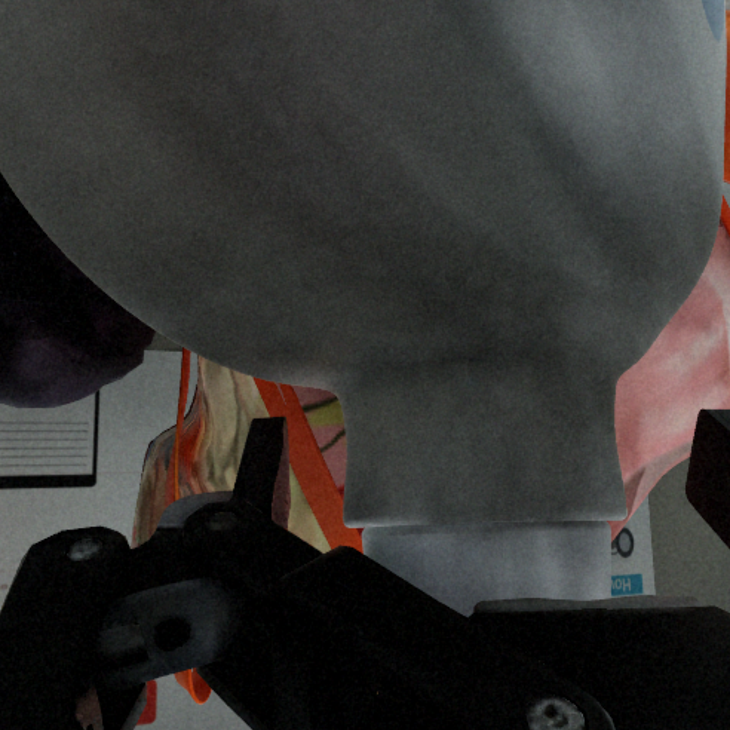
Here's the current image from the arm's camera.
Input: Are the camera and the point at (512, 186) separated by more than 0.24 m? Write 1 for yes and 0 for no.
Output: 0
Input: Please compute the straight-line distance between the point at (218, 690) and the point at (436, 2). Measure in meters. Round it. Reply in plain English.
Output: 0.11 m
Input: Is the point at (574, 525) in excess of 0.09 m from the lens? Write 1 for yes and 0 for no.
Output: 1
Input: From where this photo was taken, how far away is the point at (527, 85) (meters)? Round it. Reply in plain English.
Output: Depth: 0.12 m.
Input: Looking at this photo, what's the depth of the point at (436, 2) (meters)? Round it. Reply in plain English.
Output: I'd estimate 0.11 m.
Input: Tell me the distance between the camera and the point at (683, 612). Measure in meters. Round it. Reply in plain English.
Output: Its depth is about 0.10 m.
